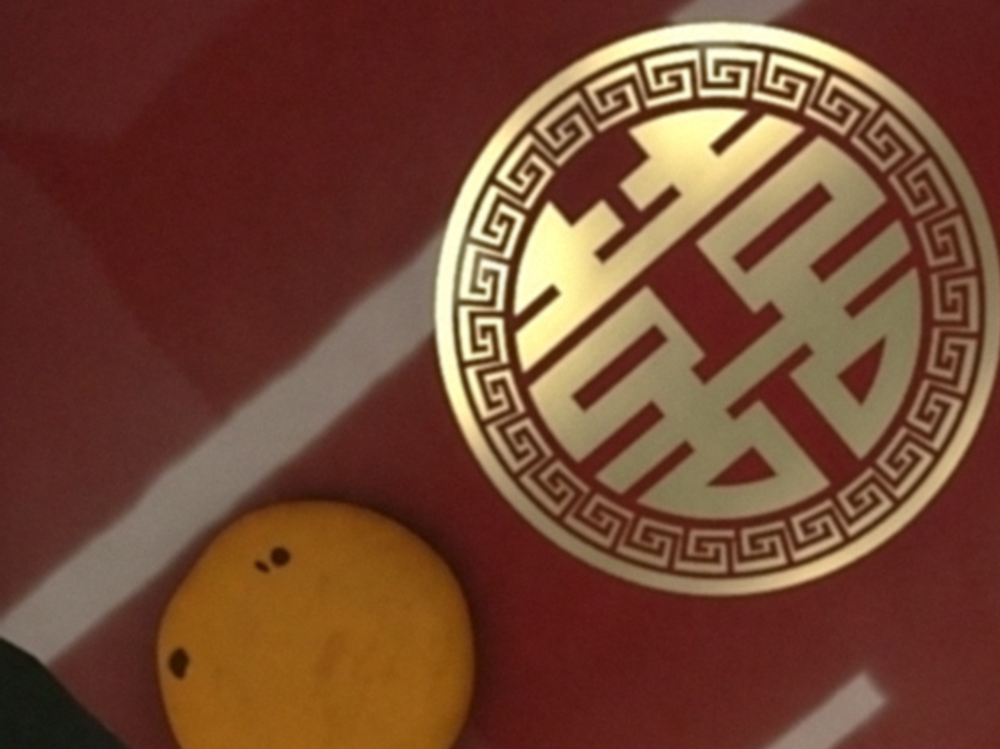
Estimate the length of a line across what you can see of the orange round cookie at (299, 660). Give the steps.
Physical span ≈ 4.1 cm
Edge pixels: (158, 660), (474, 660)
Apparent span = 474 - 158 = 316 px
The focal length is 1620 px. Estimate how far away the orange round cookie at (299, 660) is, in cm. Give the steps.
Distance from the camera = focal length * physical span / apparent span = 1620 * 4.1 / 316 = 21.0 cm
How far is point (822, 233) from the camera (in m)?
0.201
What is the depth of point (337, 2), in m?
0.198
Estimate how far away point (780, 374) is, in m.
0.204
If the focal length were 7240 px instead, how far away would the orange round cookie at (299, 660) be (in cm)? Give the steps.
Distance from the camera = focal length * physical span / apparent span = 7240 * 4.1 / 316 = 93.9 cm
